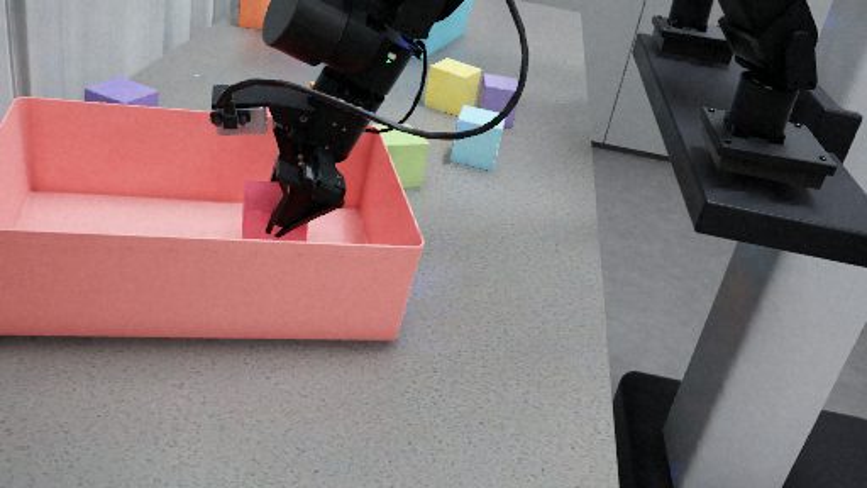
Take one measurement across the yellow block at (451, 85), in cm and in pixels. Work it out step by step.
Real span ≈ 7.9 cm
Edge pixels: (445, 113), (458, 61)
Span in pixels = √((458 − 445)² + (113 − 61)²) = 54 px
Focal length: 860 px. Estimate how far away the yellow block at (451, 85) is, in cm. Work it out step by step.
Distance from the camera = focal length × real span / span in pixels = 860 × 7.9 / 54 = 125.8 cm
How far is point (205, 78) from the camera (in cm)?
118.7
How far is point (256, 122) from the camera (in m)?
0.704
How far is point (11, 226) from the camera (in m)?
0.757
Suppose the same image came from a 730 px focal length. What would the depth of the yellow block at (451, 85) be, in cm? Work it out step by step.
Distance from the camera = focal length × real span / span in pixels = 730 × 7.9 / 54 = 106.8 cm
